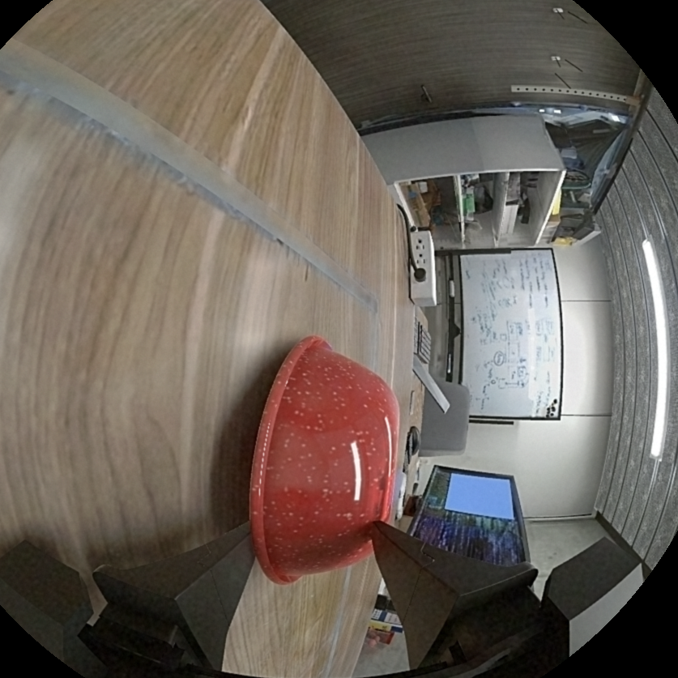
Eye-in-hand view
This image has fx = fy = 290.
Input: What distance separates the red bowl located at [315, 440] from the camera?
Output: About 116 millimeters
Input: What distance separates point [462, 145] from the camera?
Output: About 1250 millimeters
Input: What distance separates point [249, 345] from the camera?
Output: About 148 millimeters
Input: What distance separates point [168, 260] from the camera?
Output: About 100 millimeters
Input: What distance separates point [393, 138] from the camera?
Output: About 1424 millimeters
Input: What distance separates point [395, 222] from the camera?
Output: About 458 millimeters
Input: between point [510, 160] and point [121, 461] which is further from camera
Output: Point [510, 160]
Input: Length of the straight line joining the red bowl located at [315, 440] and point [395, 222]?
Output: About 432 millimeters
